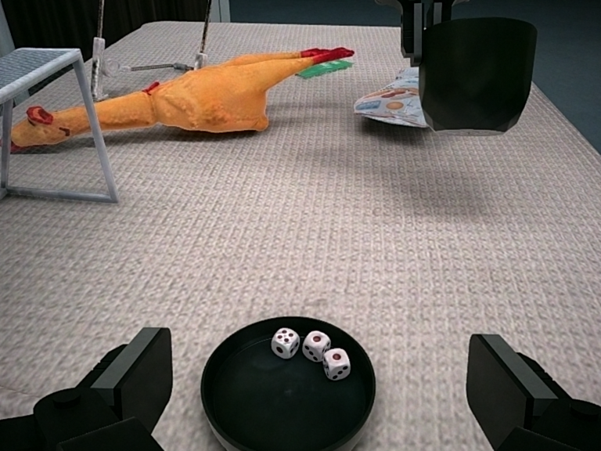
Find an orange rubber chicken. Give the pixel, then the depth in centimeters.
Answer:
(223,110), 47.3 centimeters

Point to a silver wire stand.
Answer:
(111,70)

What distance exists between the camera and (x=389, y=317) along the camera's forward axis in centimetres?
29.2

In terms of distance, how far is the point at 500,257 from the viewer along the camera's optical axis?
1.116 feet

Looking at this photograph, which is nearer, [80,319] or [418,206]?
[80,319]

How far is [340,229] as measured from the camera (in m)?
0.368

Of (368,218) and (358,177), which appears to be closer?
(368,218)

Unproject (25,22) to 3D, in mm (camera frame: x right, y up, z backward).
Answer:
(-541, 399, -971)

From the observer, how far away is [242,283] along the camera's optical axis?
31.7 cm

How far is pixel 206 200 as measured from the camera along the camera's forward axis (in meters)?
0.400

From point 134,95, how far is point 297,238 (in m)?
0.233

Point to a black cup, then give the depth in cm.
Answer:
(486, 92), 30.6 cm

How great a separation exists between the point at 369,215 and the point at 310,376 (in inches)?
6.57

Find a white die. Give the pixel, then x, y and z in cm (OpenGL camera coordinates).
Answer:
(336, 371), at (1.8, -7.1, -24.1)

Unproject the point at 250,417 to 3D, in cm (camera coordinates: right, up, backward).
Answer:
(-2.3, -8.9, -22.8)

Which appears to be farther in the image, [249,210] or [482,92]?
[249,210]

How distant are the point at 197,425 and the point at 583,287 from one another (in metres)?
0.249

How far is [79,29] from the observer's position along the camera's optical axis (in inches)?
41.68

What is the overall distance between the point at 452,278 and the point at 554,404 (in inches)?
9.00

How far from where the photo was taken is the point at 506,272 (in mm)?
326

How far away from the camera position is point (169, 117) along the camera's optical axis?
0.474 metres
